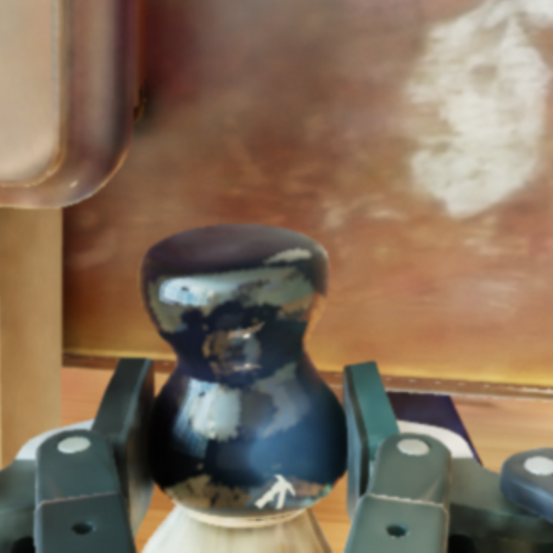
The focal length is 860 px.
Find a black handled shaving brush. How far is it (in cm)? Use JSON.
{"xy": [273, 423], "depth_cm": 15.9}
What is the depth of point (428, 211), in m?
0.324
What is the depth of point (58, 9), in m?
0.188
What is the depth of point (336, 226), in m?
0.326
